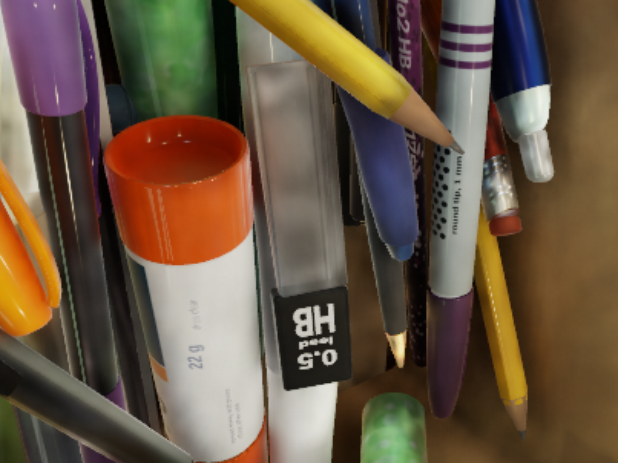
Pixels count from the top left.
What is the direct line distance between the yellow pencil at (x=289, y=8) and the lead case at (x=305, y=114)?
22 mm

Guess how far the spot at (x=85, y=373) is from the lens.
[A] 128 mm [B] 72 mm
[A] 128 mm

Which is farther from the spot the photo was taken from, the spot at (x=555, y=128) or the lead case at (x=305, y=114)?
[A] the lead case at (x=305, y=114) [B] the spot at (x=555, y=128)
[B] the spot at (x=555, y=128)

